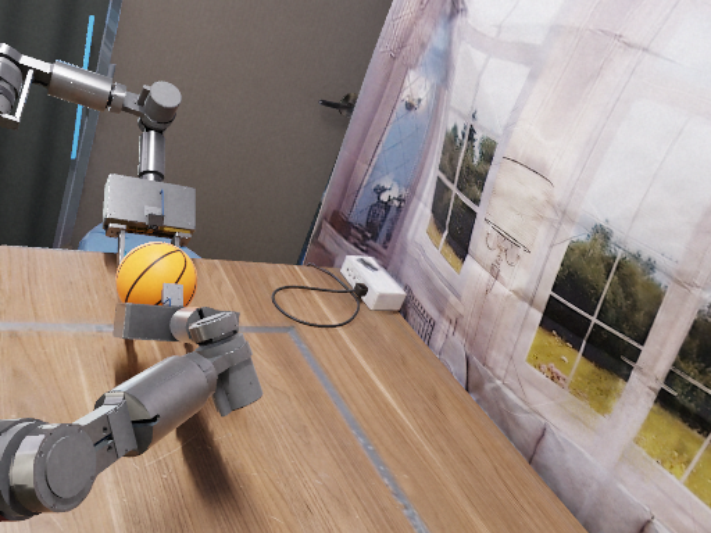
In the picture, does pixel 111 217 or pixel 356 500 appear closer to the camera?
pixel 356 500

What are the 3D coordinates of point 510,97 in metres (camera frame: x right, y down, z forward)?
(0.241, -0.262, 1.017)

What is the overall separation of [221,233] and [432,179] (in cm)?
144.9

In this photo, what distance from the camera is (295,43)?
2303 mm

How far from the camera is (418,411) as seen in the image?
105.5 cm

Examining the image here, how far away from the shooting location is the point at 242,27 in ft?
7.173

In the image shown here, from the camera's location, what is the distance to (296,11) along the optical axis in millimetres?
2248

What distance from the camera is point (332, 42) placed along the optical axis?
2.368m

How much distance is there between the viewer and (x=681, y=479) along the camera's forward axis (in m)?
0.843

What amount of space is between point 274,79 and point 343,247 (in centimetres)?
109.4

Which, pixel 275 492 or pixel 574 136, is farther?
pixel 574 136

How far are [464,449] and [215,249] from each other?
175.0 centimetres

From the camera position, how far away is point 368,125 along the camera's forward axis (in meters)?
1.416

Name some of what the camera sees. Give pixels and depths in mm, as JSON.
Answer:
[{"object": "white box", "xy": [374, 288], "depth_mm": 1289}]

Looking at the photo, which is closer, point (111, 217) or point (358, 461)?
point (358, 461)

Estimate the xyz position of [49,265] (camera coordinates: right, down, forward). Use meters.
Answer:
(-0.491, -0.001, 1.048)

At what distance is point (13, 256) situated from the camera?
1.037 metres

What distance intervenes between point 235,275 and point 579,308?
0.622 meters
